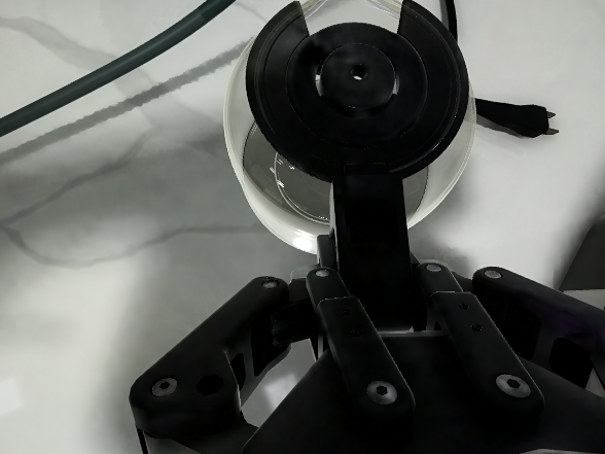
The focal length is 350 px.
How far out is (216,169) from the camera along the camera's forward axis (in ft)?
0.790

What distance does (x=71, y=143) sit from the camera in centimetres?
24.3

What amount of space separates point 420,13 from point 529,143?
0.145m

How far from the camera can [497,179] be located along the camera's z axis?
0.794ft

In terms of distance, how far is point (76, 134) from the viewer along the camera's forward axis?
0.804 ft

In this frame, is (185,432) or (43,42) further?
(43,42)

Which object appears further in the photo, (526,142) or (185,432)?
(526,142)

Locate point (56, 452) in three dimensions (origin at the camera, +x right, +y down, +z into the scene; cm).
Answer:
(-14.1, 12.9, 20.3)

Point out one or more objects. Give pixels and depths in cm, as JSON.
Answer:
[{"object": "dark teal cable", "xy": [184, 31], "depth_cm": 18.9}, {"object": "glass coffee carafe", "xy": [378, 144], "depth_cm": 14.4}, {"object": "black power cord", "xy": [506, 116], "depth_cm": 22.8}]

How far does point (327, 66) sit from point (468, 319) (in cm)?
11.1

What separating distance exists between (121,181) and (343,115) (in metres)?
0.167

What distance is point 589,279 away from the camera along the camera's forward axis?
0.203m

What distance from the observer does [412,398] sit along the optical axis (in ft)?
0.224

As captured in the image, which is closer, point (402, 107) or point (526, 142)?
point (402, 107)

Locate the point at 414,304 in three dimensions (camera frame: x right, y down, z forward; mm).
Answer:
(39, 27, 124)

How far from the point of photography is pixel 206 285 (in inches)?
8.82

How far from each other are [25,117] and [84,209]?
0.062 metres

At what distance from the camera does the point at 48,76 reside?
254 mm
